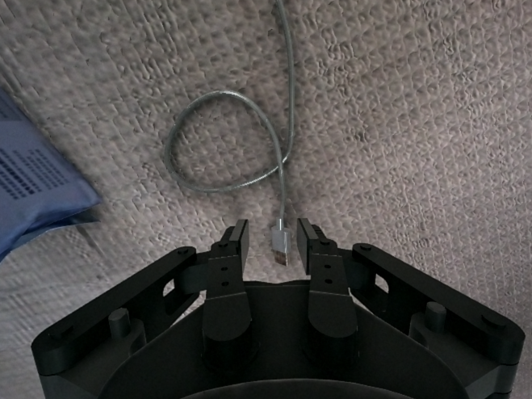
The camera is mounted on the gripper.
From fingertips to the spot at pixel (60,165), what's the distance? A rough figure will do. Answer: 15 cm in a straight line.
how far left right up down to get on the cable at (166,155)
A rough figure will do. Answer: Move 7 cm left and 5 cm up to align with the cable at (166,155).
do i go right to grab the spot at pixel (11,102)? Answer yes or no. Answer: no
